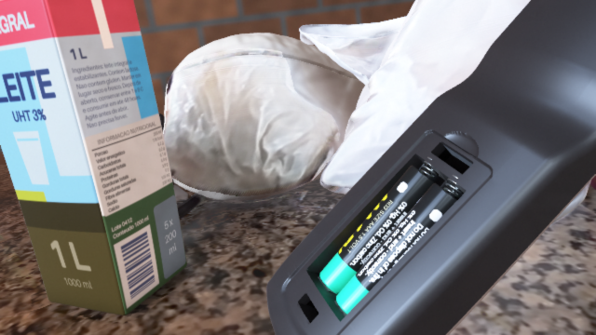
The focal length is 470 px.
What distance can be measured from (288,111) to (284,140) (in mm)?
26

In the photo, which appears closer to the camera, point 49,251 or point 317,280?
point 317,280

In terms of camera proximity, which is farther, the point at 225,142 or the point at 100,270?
the point at 225,142

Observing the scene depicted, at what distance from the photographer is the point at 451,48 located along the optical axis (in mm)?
300

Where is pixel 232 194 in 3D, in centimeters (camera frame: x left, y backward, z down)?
(6.7, -47.9, 2.8)

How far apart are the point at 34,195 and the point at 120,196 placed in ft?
0.195

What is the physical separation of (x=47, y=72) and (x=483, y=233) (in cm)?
25.6

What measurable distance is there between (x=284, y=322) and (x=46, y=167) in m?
0.225

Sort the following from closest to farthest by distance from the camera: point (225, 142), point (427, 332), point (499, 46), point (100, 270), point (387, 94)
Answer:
point (427, 332) → point (499, 46) → point (100, 270) → point (387, 94) → point (225, 142)

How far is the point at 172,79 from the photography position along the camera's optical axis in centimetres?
48.2

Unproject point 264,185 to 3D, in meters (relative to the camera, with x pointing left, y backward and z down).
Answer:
(0.033, -0.453, 0.017)

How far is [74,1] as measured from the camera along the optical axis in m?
0.275

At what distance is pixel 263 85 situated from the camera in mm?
436

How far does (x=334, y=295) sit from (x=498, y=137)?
65 mm

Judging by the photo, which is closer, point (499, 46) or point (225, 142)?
point (499, 46)

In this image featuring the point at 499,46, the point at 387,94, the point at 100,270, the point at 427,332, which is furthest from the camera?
the point at 387,94

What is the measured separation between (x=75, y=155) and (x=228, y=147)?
0.538ft

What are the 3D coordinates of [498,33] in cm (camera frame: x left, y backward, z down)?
(-12.1, -28.5, -8.1)

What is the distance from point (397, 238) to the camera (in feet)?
0.424

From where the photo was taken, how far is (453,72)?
0.991ft

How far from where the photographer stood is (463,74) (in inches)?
11.76

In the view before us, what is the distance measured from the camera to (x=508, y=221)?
11.5 cm

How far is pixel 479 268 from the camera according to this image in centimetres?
11.9
